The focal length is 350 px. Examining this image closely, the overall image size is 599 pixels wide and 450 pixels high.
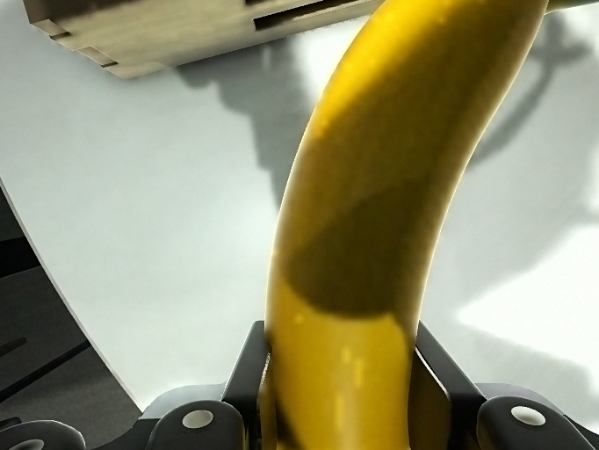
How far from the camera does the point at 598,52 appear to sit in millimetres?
148

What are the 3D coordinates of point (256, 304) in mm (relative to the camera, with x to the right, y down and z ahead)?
(-20, 38, 168)

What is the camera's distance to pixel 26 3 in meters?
0.106

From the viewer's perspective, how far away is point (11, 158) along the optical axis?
16.6cm

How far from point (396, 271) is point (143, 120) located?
0.144 meters

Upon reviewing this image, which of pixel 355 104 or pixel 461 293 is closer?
pixel 355 104

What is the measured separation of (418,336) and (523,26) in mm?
64

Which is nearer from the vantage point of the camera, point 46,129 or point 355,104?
point 355,104

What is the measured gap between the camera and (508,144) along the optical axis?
0.154 m

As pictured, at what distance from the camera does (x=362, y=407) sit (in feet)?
0.218

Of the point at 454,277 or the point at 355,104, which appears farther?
the point at 454,277

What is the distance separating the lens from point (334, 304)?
2.52 inches

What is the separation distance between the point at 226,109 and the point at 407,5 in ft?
0.366

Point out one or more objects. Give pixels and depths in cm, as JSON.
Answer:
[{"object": "yellow banana", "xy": [370, 110], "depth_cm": 6.0}]

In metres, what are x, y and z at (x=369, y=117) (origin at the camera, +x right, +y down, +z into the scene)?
(0.012, -0.019, 0.060)

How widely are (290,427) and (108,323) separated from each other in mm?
136

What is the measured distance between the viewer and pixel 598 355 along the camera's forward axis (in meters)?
0.163

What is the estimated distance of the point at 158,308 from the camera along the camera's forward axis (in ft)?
0.560
